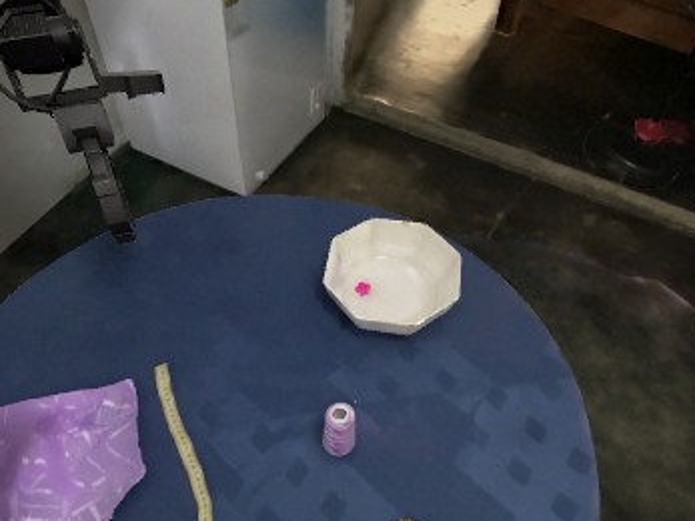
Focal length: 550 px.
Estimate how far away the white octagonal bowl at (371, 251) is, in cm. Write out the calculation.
Actual size ≈ 22.8 cm
Edge pixels: (326, 268), (460, 285)
Size in pixels = √((460 - 326)² + (285 - 268)²) = 135 px
Distance from the camera = focal length × actual size / size in pixels = 550 × 22.8 / 135 = 92.9 cm
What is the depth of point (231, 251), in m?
1.01
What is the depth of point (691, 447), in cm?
171.3
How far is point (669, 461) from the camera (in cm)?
168.0
